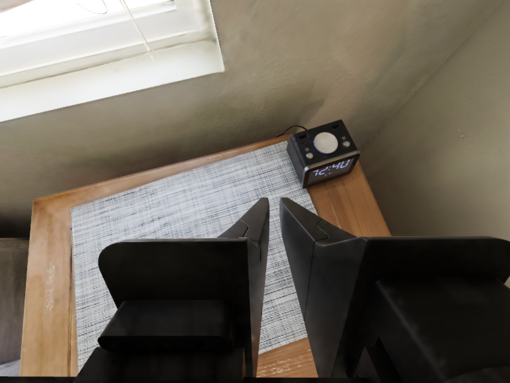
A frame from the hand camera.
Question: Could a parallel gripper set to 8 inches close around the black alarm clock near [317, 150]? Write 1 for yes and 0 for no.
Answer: 1

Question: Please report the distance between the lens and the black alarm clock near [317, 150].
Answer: The camera is separated from the black alarm clock near [317, 150] by 12.7 inches.

